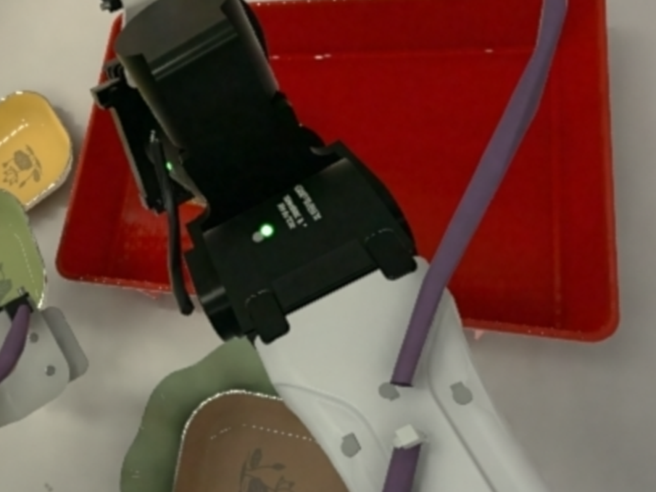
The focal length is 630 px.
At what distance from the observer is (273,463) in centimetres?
54.1

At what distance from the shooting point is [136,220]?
62.7cm

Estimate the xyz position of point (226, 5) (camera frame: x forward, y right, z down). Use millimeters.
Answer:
(247, -41, -96)

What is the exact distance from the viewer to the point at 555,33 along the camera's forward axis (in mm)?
238

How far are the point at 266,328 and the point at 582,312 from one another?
373mm

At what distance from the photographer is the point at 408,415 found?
0.659 ft

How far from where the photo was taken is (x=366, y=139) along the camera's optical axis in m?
0.632

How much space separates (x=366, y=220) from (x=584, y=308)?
345 millimetres

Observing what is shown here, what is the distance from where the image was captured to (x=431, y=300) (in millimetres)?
209

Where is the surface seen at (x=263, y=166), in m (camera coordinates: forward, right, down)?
(0.271, -0.029, -0.034)

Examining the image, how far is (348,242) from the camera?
9.21 inches

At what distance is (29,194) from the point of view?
2.133 feet

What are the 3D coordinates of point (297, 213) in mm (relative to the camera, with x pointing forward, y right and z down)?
(245, -14, -13)

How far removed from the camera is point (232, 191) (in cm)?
27.2

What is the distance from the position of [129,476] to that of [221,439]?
0.084 meters

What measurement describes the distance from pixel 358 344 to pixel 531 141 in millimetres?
450
